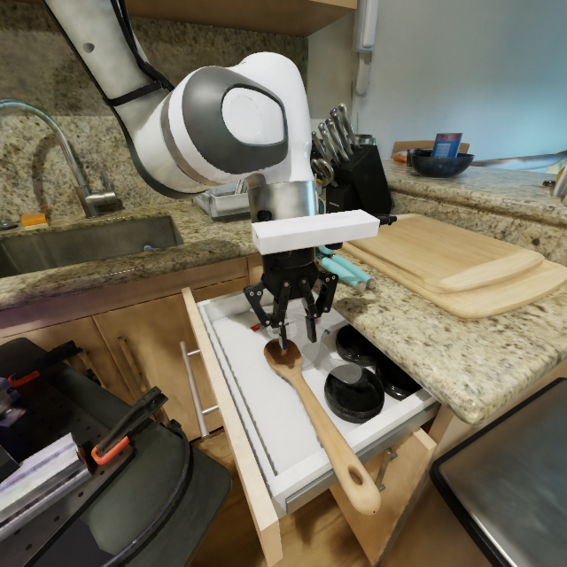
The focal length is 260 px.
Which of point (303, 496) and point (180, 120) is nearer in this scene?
point (180, 120)

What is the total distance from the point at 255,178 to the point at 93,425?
1.381ft

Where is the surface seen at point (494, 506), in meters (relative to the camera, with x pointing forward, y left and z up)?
(0.368, -0.300, -0.317)

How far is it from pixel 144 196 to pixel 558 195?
4.230 feet

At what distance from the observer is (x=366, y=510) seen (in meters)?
0.24

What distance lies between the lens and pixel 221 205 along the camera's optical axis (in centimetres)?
79.1

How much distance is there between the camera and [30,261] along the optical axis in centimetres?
88.3

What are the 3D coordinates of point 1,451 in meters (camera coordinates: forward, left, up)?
(0.292, 0.318, -0.189)

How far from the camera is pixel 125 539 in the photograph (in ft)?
0.92

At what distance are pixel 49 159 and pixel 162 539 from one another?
3.751 feet

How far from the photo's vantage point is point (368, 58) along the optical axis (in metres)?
1.24

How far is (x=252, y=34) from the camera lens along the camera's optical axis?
985 mm

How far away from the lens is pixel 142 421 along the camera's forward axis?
0.38m

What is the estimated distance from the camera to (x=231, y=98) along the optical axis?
218 mm

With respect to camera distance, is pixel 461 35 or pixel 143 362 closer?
pixel 143 362

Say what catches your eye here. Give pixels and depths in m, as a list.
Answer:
- black bowl (420, 164): 0.824 m
- wooden spoon (339, 448): 0.294 m
- open drawer (266, 407): 0.421 m
- chopping board (491, 259): 0.508 m

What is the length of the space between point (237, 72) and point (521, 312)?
0.52 meters

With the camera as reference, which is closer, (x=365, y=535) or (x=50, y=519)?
(x=50, y=519)
